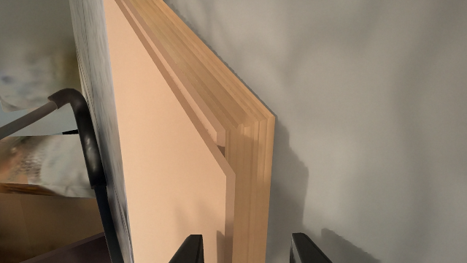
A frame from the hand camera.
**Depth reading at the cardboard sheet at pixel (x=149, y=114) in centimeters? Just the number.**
16.5

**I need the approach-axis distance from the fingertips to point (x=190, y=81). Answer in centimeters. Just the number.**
5.3

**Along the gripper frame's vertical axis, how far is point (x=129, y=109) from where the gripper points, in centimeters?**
1.1 down

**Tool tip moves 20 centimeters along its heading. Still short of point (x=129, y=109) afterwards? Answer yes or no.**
no

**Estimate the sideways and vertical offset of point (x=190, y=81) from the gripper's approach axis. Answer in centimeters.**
1.5 left; 1.9 up

